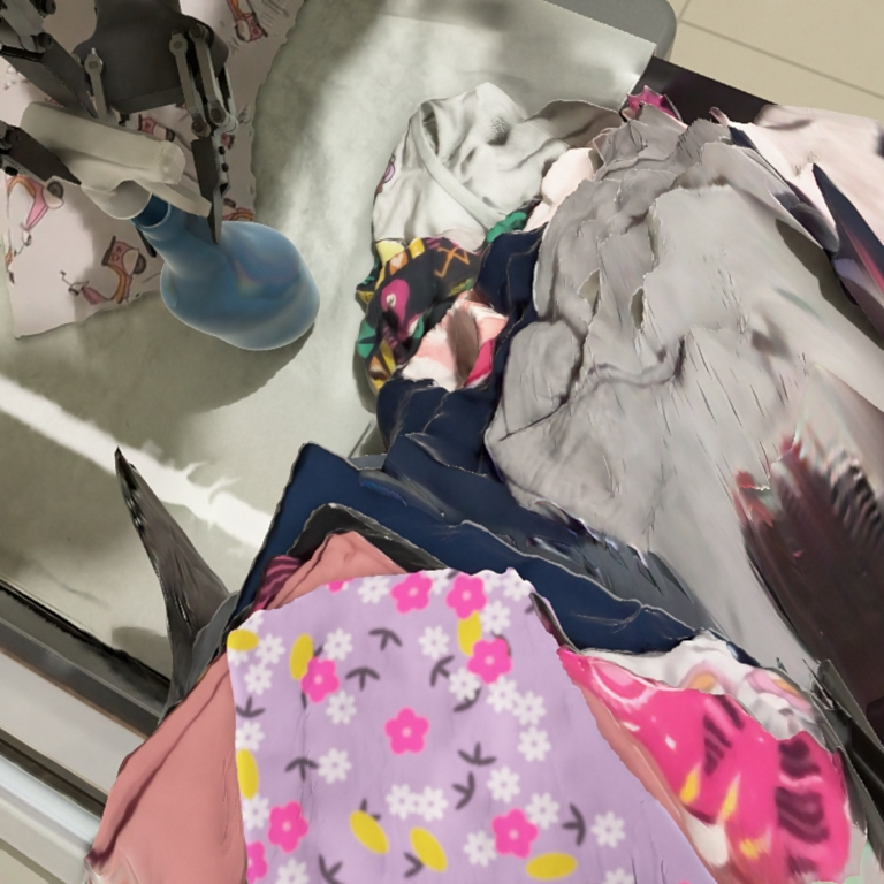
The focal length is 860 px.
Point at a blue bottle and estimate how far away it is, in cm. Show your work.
Pixel: (207, 287)
Edges: (205, 332), (236, 221)
Size in the image = √((236 - 205)² + (332 - 221)²) = 115 px
Actual size ≈ 7.9 cm
Distance = focal length × actual size / size in the image = 860 × 7.9 / 115 = 59.1 cm
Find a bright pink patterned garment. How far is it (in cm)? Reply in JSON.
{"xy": [746, 797], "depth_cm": 34.9}
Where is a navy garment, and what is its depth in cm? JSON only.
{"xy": [424, 446], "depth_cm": 47.6}
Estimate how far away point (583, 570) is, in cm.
48.0
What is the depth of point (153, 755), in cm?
37.1
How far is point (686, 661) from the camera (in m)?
0.409
